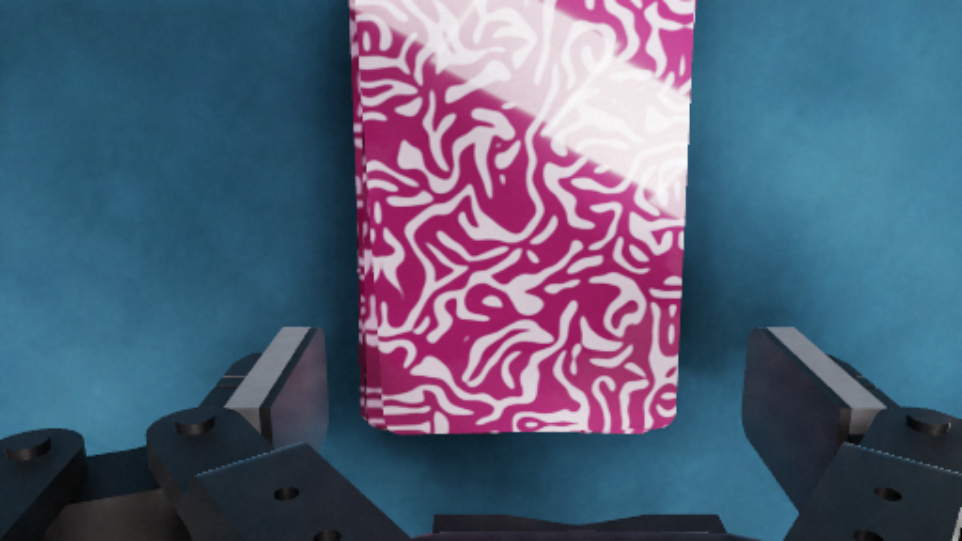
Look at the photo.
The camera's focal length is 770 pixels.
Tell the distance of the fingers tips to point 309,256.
5.2cm.
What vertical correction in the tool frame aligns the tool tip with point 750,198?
Up 3.1cm.
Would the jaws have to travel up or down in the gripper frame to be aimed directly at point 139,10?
Up.
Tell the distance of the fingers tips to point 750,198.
5.6cm.
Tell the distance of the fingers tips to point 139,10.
10.1cm.
